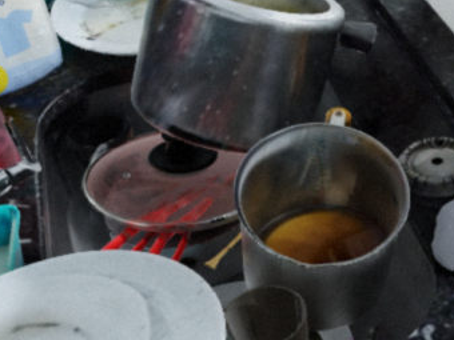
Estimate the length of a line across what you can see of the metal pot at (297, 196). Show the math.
Actual span ~ 18.7 cm
Edges: (311, 122), (340, 327)
Span in pixels = sqrt((340 - 311)**2 + (327 - 122)**2) = 207 px
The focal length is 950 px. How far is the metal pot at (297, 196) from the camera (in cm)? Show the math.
Depth = focal length * actual span / span in pixels = 950 * 18.7 / 207 = 85.8 cm
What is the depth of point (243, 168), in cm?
82.6
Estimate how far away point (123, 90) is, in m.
1.12
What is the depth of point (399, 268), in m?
0.91
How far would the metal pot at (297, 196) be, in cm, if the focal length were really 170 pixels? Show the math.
Depth = focal length * actual span / span in pixels = 170 * 18.7 / 207 = 15.4 cm
